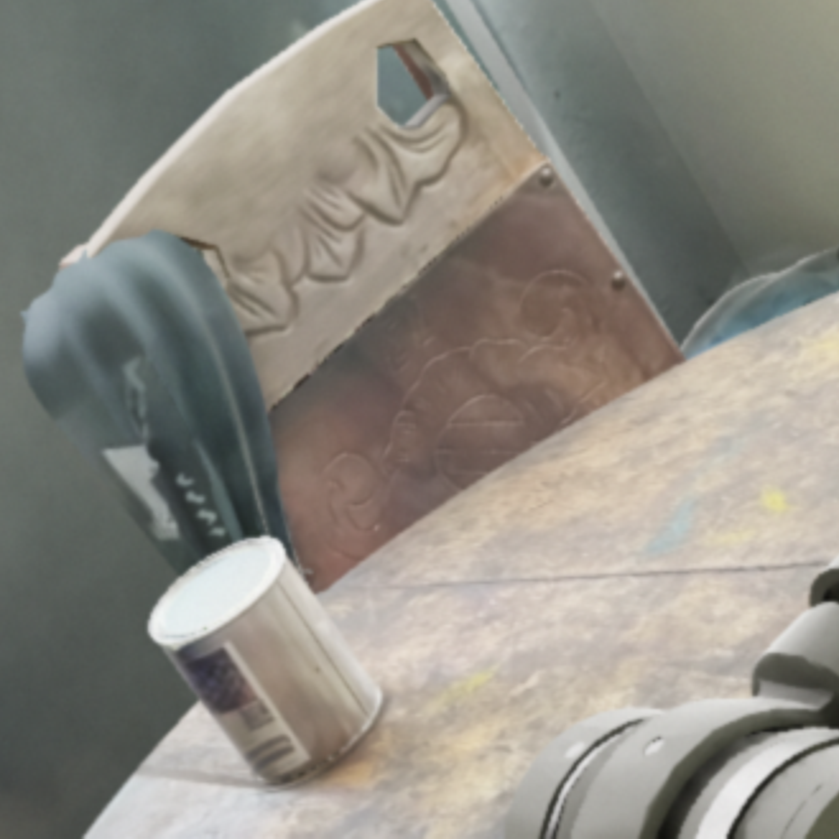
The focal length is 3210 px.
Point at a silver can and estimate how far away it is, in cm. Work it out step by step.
Location: (286, 730)
Edges: (204, 705), (328, 619)
Size in pixels = √((328 - 204)² + (705 - 619)²) = 151 px
Real size ≈ 9.8 cm
Depth = focal length × real size / size in pixels = 3210 × 9.8 / 151 = 208.3 cm
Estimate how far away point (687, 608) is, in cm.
201.7
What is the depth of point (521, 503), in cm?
227.5
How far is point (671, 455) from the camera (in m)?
2.217
